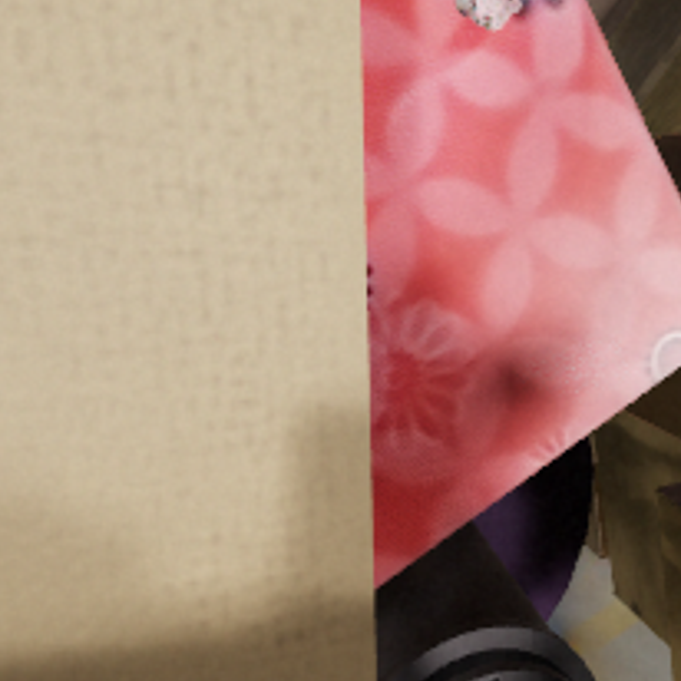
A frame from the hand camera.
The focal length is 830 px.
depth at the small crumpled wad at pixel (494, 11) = 0.365 metres
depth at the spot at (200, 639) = 0.138 metres
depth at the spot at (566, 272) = 0.421 metres
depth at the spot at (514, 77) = 0.399 metres
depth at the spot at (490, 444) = 0.430 metres
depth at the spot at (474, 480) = 0.432 metres
